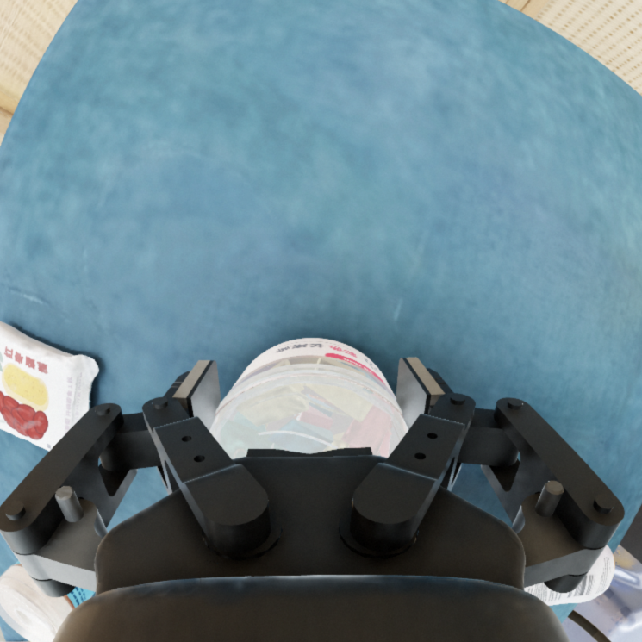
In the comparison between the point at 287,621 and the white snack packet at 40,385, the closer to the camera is the point at 287,621.
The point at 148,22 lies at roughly 191 millimeters from the camera.
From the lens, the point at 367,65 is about 204 millimeters away.
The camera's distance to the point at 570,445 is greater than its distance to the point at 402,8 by 31 millimeters.
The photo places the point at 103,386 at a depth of 211 millimeters.
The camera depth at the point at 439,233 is 214 millimeters.
